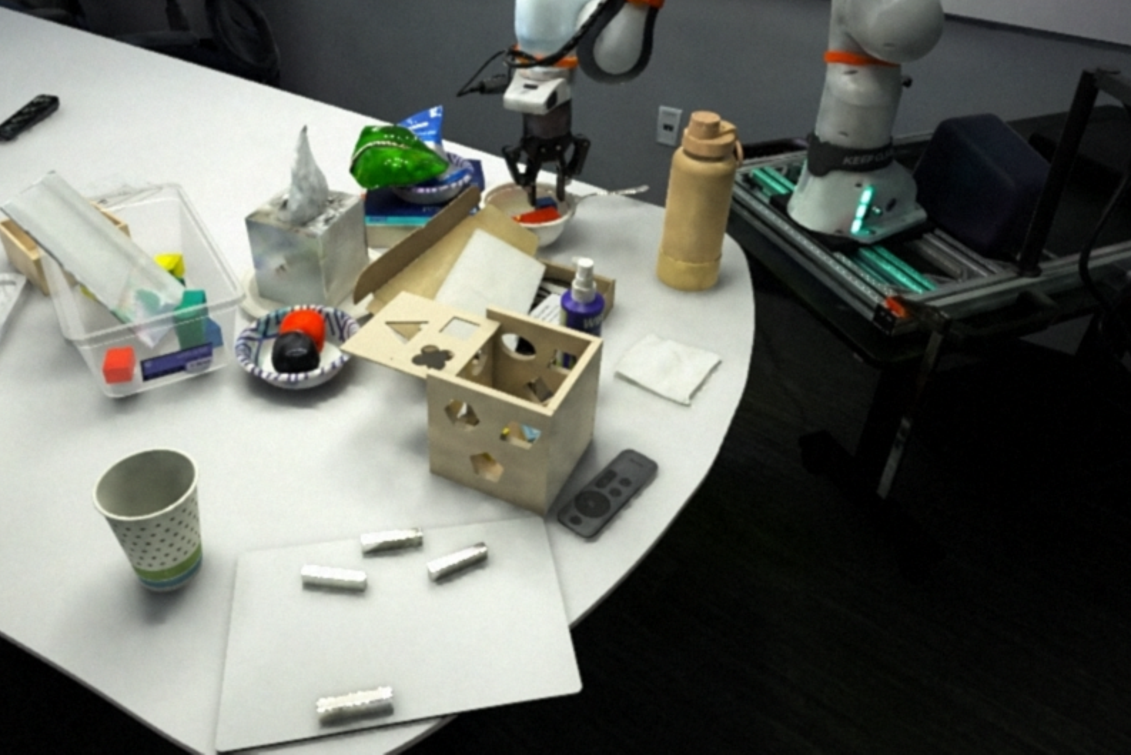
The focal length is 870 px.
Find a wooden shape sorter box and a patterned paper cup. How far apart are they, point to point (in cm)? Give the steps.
Wooden shape sorter box: pixel (495, 376), depth ~ 103.5 cm
Patterned paper cup: pixel (159, 504), depth ~ 84.4 cm
Offset across the image ~ 33.3 cm
Depth offset = 103.5 - 84.4 = 19.1 cm
Total distance = sqrt(offset across the image**2 + depth offset**2) = sqrt(33.3**2 + 19.1**2) = 38.4 cm
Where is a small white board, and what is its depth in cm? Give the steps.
Location: (411, 648)
Edges: (226, 654), (561, 599)
Apparent span = sqrt((561 - 226)**2 + (654 - 599)**2) = 339 px
True span ~ 30.5 cm
Depth = focal length * true span / apparent span = 870 * 30.5 / 339 = 78.3 cm
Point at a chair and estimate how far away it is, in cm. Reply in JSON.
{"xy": [254, 64], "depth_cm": 273.2}
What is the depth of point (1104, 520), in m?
2.01
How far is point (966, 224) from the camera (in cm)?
139.9
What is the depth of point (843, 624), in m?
1.74
